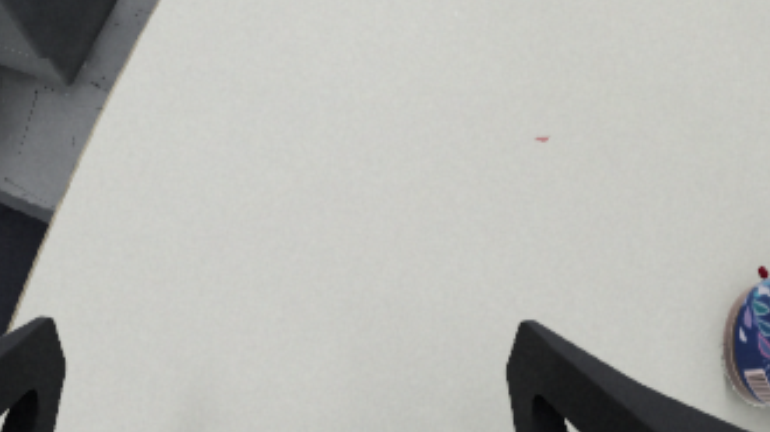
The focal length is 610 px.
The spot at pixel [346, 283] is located 0.11 m from the end effector's fingertips.
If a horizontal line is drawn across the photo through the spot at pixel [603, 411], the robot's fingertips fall above it.
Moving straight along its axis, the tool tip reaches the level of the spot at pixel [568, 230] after 0.11 m.
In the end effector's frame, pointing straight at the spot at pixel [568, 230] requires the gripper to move down.
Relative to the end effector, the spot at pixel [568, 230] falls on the right.
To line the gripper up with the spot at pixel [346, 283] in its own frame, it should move 0.02 m to the right and 0.05 m down.
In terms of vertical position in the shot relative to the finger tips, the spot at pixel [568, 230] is further up.
